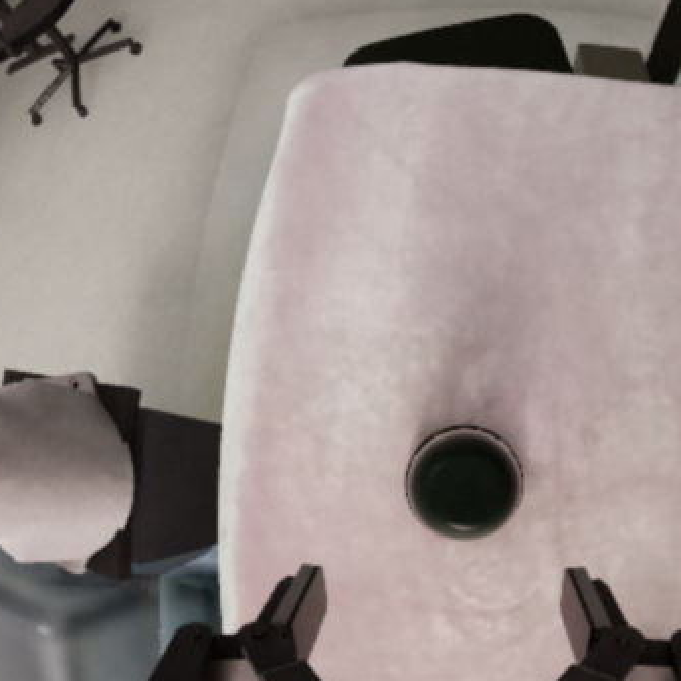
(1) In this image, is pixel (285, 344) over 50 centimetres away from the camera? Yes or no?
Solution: No.
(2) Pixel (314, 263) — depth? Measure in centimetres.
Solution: Roughly 39 centimetres.
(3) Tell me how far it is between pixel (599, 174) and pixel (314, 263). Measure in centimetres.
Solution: Roughly 26 centimetres.
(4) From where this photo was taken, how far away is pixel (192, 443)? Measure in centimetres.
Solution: Roughly 47 centimetres.
